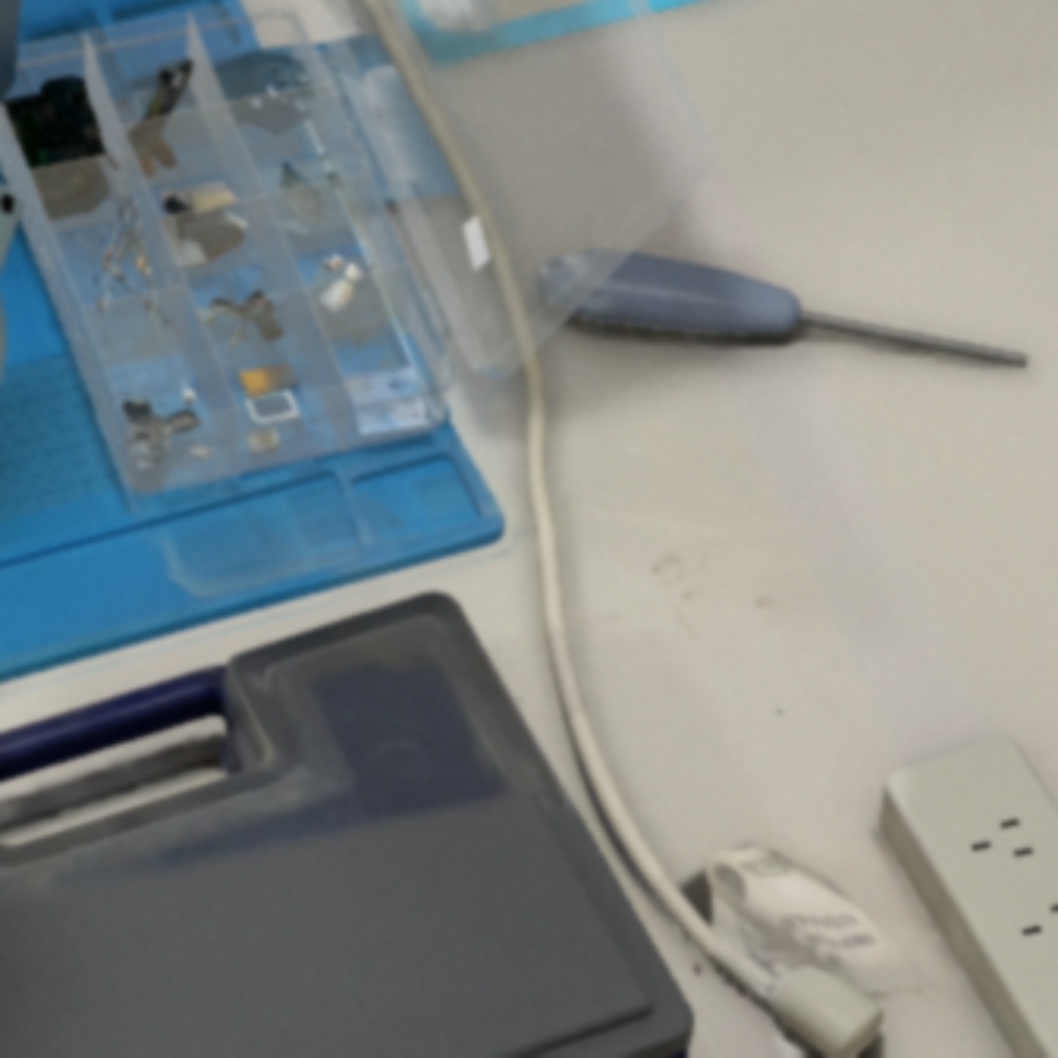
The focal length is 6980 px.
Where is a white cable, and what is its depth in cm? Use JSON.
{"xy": [795, 999], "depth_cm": 218.4}
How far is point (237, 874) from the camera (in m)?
2.16
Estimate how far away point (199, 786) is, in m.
2.19
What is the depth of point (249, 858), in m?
2.16
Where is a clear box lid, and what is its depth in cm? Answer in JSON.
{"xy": [529, 86], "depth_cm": 236.2}
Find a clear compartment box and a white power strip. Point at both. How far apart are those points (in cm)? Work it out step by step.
Clear compartment box: pixel (108, 346), depth ≈ 234.7 cm
White power strip: pixel (1034, 940), depth ≈ 219.3 cm
Gap across the image ≈ 35.3 cm
Depth gap = 234.7 − 219.3 = 15.4 cm
Total distance = √(gap across the image² + depth gap²) = √(35.3² + 15.4²) = 38.5 cm
